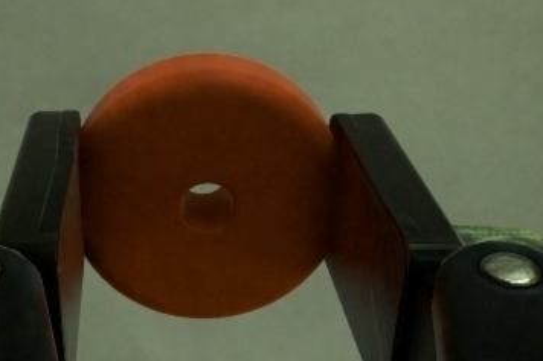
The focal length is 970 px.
Hey, how wide's the orange disc at (163, 258)?
A) 3.3 cm
B) 6.4 cm
A

